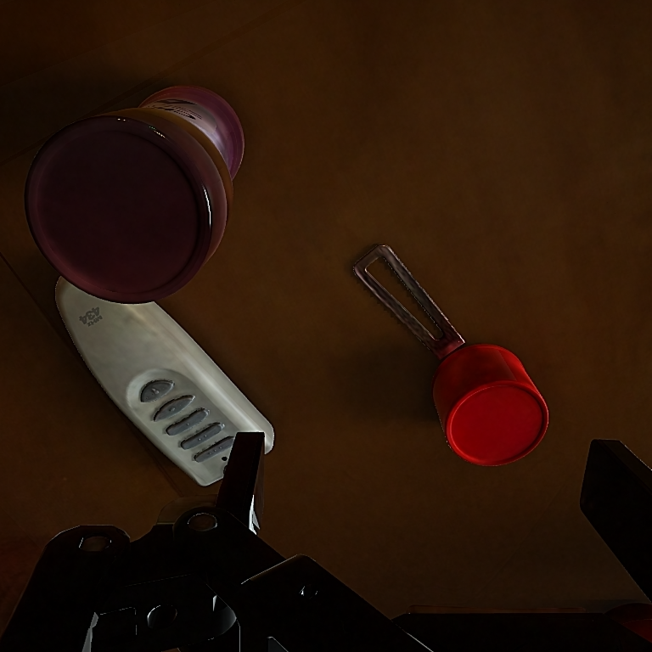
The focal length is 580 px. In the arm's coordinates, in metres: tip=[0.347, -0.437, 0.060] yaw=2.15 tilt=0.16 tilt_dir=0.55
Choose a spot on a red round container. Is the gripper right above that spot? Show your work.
Red round container: at (482, 406)
Going straight down, the gripper lands at: (375, 285)
Error right in the picture ≈ 0.050 m
Error up in the picture ≈ -0.046 m
Picture right, in the arm's axes = (cos(yaw), sin(yaw)) = (cos(2.15), sin(2.15)) = (-0.547, 0.837)
Picture up, in the arm's axes = (-sin(yaw), cos(yaw)) = (-0.837, -0.547)
Move = error right × picture right + error up × picture up = 0.050 × (-0.547, 0.837) + (-0.046) × (-0.837, -0.547) = (0.011, 0.067) m
Goal = tip + move = (0.347, -0.437) + (0.011, 0.067) = (0.358, -0.370) m
Length of the move = √(0.011² + 0.067²) = 0.068 m
Lined up (within 0.02 m)? 0.068 ≥ 0.02, so no
